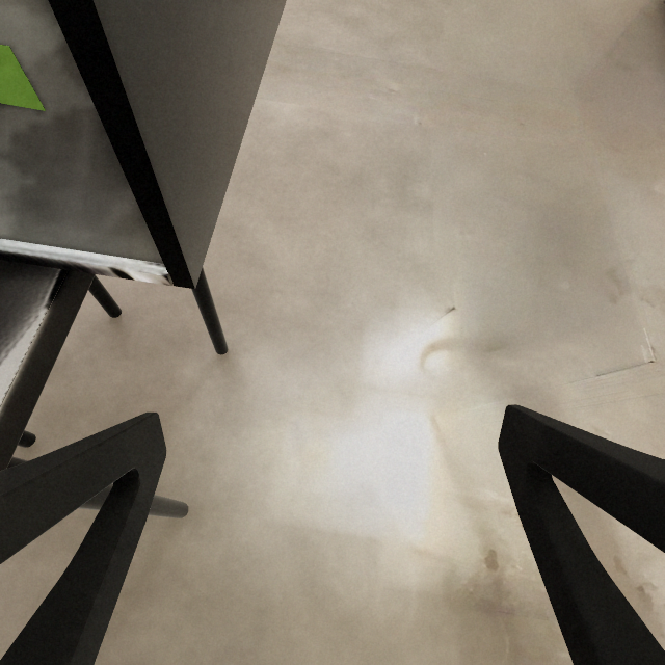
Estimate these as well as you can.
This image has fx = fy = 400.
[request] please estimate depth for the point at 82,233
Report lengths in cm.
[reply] 21.0 cm
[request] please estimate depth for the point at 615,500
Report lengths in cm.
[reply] 6.3 cm
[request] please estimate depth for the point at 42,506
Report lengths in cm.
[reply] 6.3 cm
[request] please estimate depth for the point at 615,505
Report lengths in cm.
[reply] 6.3 cm
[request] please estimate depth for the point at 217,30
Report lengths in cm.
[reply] 20.9 cm
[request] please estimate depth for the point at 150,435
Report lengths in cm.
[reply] 9.8 cm
